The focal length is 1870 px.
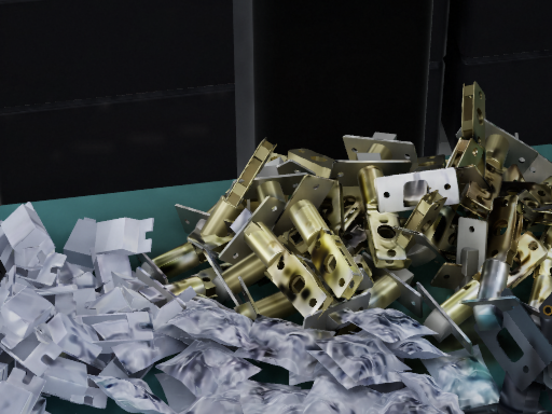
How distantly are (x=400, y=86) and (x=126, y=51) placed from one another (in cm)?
74.9

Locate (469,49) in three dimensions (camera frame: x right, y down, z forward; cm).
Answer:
(25.2, -20.6, 243.4)

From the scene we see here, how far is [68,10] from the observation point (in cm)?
228.5

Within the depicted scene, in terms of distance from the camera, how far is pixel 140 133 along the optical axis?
243.9cm

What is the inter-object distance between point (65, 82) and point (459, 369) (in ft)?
3.839

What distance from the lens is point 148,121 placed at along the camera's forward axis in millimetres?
2427

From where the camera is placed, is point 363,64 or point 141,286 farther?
point 363,64

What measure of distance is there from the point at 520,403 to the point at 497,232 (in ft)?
0.411

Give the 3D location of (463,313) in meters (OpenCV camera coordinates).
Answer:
(0.130, 0.074, 1.298)

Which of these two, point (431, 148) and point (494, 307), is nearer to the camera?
point (494, 307)

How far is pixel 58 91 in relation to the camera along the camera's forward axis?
7.772 feet

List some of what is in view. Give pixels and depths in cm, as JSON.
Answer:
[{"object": "door latch", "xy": [198, 218], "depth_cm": 138.4}, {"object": "plastic bag", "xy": [364, 382], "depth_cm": 123.8}]

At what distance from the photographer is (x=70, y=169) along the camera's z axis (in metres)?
2.462

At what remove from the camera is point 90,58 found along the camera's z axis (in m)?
2.342

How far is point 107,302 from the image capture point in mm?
1306

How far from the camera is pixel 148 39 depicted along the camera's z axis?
7.663 ft

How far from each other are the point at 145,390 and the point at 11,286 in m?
0.120
